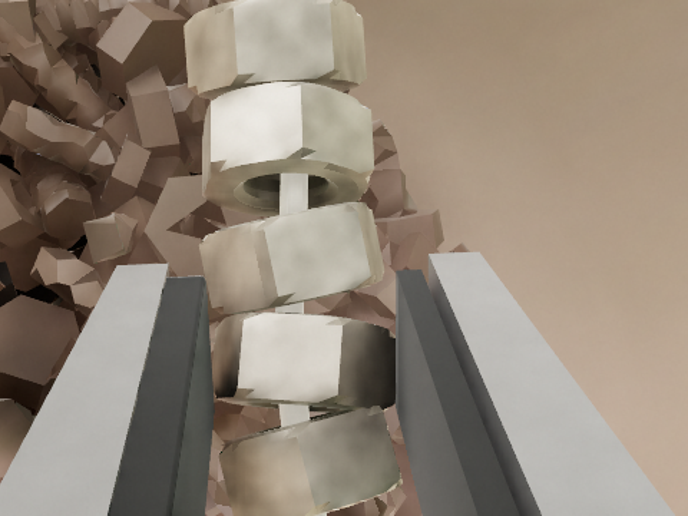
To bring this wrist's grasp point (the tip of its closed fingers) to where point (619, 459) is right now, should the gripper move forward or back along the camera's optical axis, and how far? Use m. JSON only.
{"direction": "back", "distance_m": 0.029}

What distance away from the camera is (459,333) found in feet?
0.226

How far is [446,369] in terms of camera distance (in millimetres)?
64

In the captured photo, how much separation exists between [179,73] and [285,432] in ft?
0.269

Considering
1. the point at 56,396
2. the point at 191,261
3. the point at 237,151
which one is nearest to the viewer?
the point at 56,396

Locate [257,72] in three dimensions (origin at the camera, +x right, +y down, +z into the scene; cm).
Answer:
(-0.7, -1.5, 8.1)

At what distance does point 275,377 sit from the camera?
7.8 cm

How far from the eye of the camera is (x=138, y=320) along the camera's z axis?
70 mm

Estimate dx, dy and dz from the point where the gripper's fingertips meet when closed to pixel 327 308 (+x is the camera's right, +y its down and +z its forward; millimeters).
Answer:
(1, 0, 48)

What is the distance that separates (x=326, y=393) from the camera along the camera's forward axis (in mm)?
77

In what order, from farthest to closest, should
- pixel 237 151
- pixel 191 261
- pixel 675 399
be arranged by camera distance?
pixel 675 399 > pixel 191 261 > pixel 237 151

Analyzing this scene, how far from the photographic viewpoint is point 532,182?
165 millimetres

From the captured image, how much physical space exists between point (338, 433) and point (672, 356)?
0.313 ft

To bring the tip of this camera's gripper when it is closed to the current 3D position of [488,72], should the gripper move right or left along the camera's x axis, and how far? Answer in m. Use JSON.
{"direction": "right", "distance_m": 0.026}

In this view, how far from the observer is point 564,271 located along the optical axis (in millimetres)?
166

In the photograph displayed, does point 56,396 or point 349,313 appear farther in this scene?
point 349,313

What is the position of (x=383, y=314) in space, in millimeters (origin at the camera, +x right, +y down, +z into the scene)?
(5, 7, 135)

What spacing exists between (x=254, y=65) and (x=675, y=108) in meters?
0.087

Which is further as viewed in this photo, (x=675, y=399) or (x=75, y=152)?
(x=675, y=399)

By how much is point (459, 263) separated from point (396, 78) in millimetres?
93

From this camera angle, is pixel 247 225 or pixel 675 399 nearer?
pixel 247 225

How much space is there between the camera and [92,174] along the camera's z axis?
137mm

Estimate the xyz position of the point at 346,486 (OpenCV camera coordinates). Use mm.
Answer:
(0, 17, 77)

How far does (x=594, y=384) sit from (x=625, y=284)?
0.058ft

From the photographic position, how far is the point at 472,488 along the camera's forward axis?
2.04 inches

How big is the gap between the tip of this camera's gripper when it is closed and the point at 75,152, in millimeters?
66
